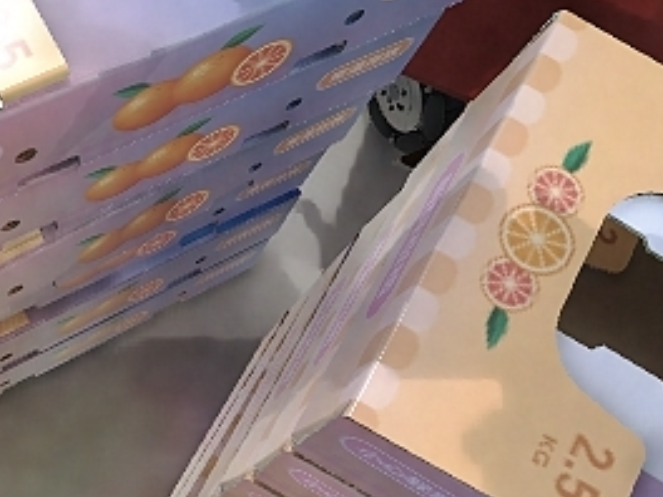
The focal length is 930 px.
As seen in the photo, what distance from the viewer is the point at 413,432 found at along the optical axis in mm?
417

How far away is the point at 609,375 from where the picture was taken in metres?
0.46

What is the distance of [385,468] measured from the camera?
1.477ft

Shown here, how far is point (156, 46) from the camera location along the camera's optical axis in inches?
17.85

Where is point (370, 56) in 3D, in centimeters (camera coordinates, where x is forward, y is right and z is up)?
(63.0, 2.2, 12.0)

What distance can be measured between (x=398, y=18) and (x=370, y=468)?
0.28 metres

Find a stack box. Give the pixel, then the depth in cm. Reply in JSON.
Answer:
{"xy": [124, 289], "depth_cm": 81.1}

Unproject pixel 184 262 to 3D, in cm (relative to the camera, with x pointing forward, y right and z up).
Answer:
(84.5, -13.4, -1.2)

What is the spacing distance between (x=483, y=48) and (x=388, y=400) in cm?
53.8

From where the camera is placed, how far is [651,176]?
1.648 feet

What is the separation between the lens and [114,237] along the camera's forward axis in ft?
2.15

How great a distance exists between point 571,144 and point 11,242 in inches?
13.01

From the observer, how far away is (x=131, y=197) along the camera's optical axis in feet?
2.04

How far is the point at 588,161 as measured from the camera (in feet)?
1.63
